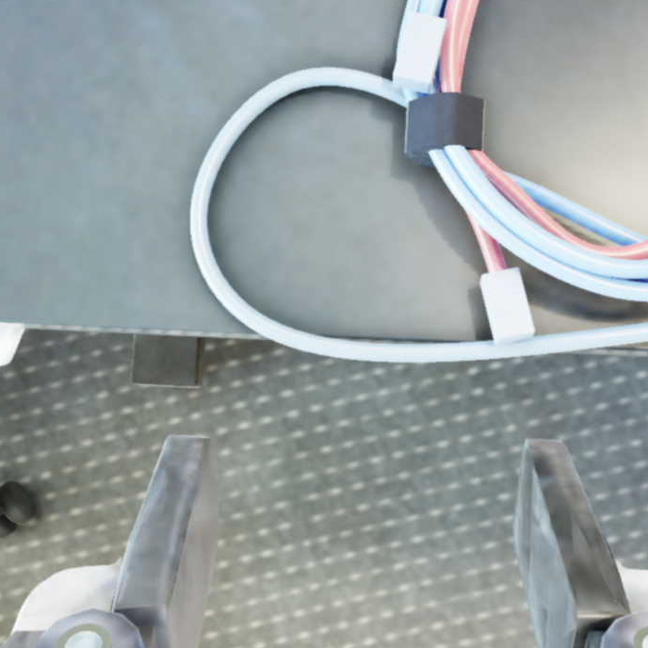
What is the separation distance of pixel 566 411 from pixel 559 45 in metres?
0.694

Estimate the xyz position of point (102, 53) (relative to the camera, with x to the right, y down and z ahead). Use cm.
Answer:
(-7.4, -9.0, 28.9)

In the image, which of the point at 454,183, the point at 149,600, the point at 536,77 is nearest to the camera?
the point at 149,600

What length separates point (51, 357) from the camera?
0.977 meters

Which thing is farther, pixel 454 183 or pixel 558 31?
pixel 558 31

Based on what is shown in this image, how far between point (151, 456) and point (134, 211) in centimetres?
70.8

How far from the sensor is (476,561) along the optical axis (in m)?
0.904

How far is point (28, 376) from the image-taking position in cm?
97.6

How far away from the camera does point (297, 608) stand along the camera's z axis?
2.998 ft

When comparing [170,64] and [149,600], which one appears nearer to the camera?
[149,600]

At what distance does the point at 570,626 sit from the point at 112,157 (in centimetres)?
22.5

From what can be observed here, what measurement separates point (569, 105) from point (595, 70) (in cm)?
1.4

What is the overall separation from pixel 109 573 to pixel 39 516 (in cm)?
90.9

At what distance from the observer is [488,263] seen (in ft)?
0.853

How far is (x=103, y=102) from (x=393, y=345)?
0.126m

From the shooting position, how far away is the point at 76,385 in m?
0.970

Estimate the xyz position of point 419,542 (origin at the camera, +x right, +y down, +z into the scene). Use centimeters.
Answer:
(10.4, 23.6, 91.2)

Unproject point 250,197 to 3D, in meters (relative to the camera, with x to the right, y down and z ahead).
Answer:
(-0.024, -0.041, 0.278)

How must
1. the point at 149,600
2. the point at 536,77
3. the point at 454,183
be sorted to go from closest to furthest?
the point at 149,600 < the point at 454,183 < the point at 536,77

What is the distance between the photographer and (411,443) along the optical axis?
3.043ft

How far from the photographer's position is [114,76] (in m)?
0.287

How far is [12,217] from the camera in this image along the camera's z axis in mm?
284

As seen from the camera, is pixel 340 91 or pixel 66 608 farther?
pixel 340 91
